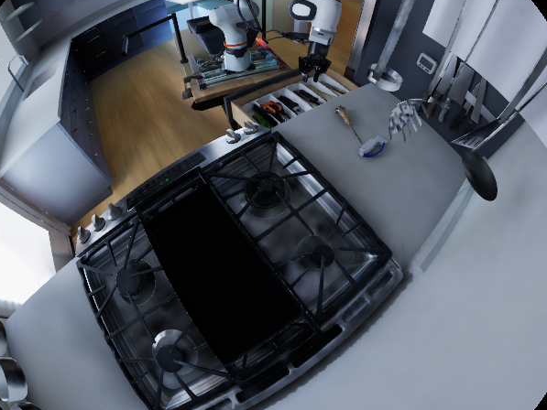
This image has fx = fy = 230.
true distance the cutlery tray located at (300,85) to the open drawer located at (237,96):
36.1 centimeters
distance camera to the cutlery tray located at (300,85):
109.4 centimeters
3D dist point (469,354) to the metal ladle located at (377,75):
38.4 centimeters
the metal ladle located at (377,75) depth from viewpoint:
28.5 centimeters
